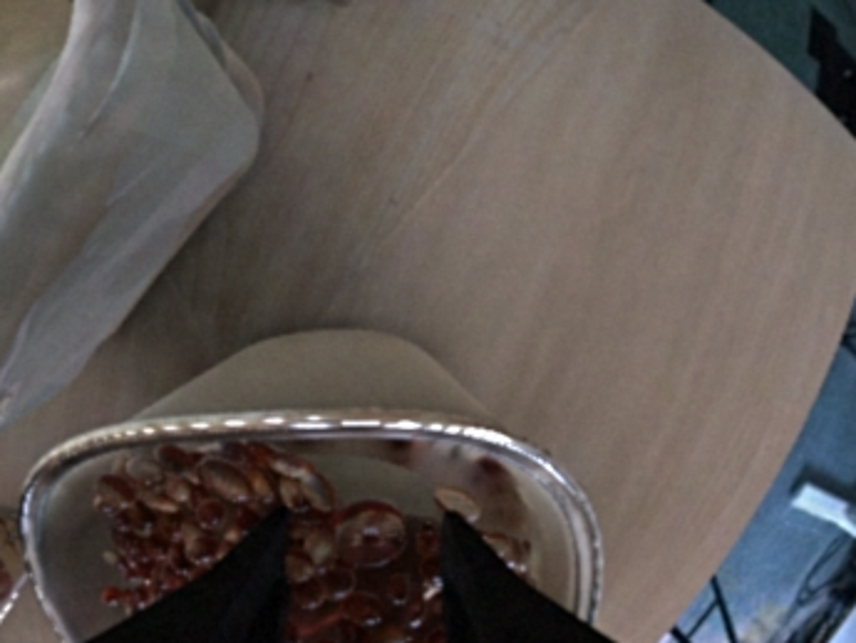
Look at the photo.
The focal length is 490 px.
Prompt: to reach the spot at pixel [490, 512] do the jaws go right?
Response: yep

Prompt: Are the gripper fingertips closer than 200 millimeters to the spot at pixel [40, 55]?
Response: nope

Prompt: How far should I advance the hand so its fingertips are level with the spot at pixel [490, 512], in millimetres?
Response: 21 millimeters

